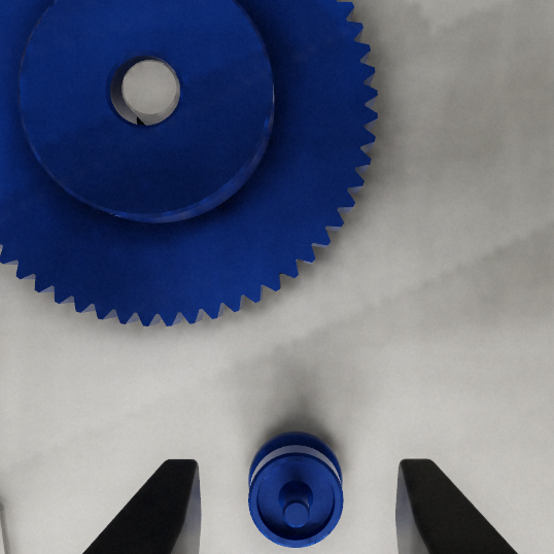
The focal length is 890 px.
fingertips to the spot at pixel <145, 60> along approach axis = 2.8 cm
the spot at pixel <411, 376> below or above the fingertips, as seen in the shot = Above
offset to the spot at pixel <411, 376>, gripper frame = Right by 1.7 cm / up by 0.2 cm / forward by 2.4 cm
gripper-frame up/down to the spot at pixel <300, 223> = Up by 2.7 cm
